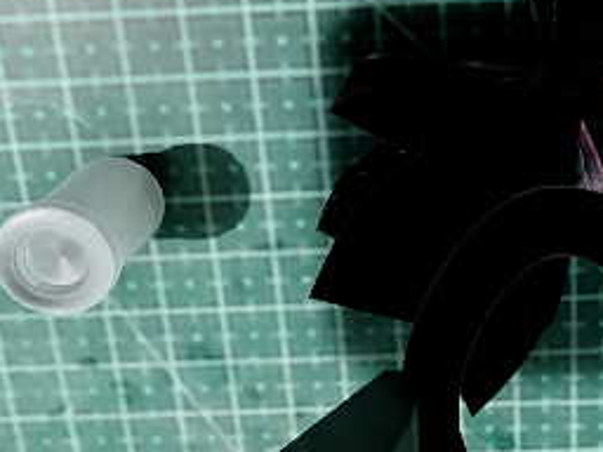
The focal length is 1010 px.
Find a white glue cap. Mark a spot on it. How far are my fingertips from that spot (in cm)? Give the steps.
Where the fingertips would meet: at (545, 418), depth ≈ 11.2 cm
White glue cap: at (90, 248), depth ≈ 13.8 cm
Ahead = object depth − fingertip depth = 13.8 − 11.2 = 2.6 cm
Right of the fingertips ≈ -6.0 cm
Down from the fingertips ≈ -1.9 cm
Distance = √(ahead² + right² + down²) = √(2.6² + (-6.0)² + (-1.9)²) = 6.8 cm
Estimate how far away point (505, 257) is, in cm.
9.7
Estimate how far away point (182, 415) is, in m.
0.181
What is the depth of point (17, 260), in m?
0.139
